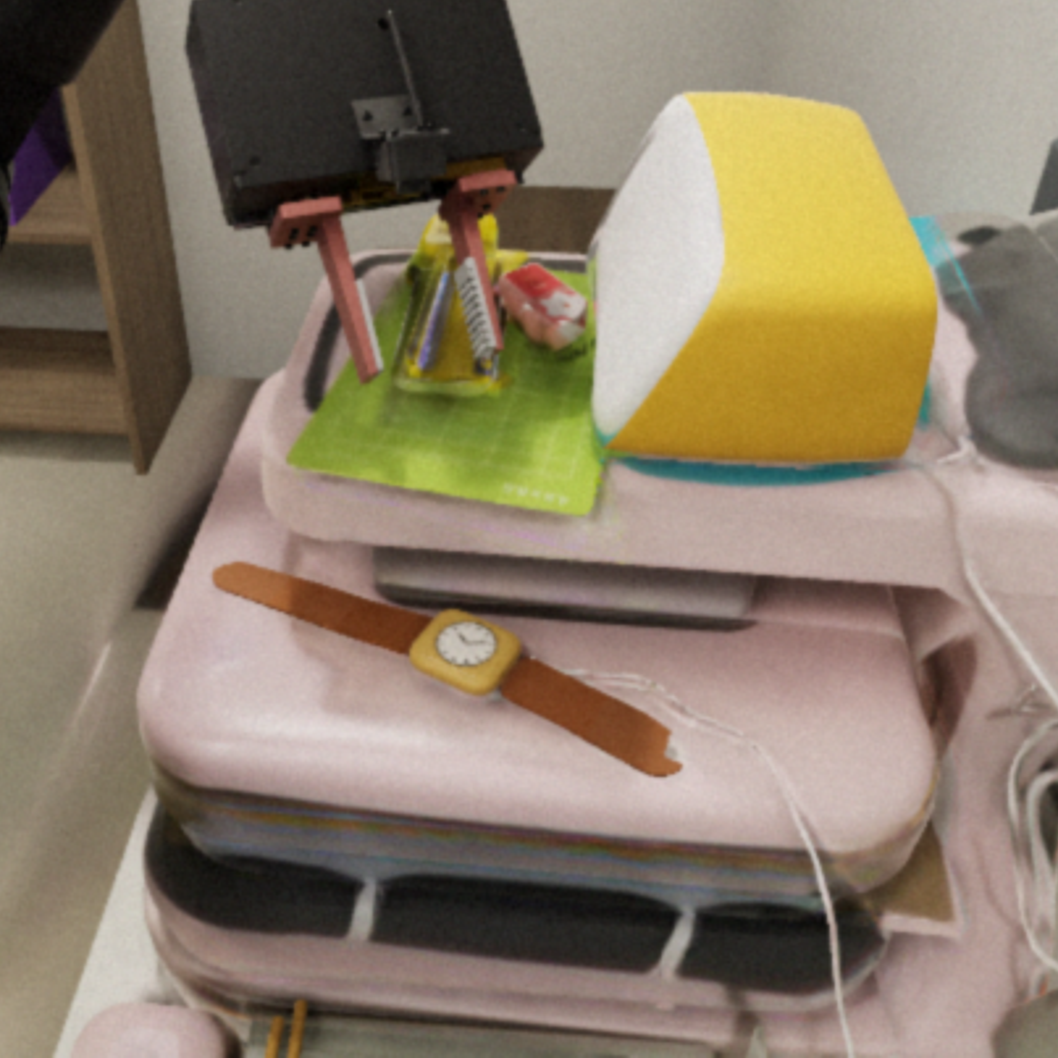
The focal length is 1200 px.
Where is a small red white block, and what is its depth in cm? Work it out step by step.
Pixel: (526, 297)
Edge pixels: (509, 272), (577, 339)
Apparent size = √((577 − 509)² + (339 − 272)²) = 95 px
Real size ≈ 5.2 cm
Distance = focal length × real size ÷ apparent size = 1200 × 5.2 ÷ 95 = 65.7 cm
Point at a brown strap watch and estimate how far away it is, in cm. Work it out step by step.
Pixel: (431, 652)
Edge pixels: (265, 567), (669, 742)
Apparent size = √((669 − 265)² + (742 − 567)²) = 440 px
Real size ≈ 22.9 cm
Distance = focal length × real size ÷ apparent size = 1200 × 22.9 ÷ 440 = 62.5 cm
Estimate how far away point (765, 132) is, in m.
0.58
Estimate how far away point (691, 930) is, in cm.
58.3
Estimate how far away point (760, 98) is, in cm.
62.2
